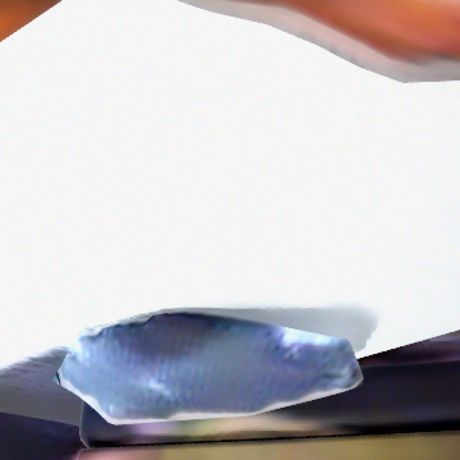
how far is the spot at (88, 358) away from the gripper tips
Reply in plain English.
Distance from the claw tips to the spot at (88, 358) is estimated at 230 millimetres.
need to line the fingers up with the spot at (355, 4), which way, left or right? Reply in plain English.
With respect to the fingers, the spot at (355, 4) is located on the right.
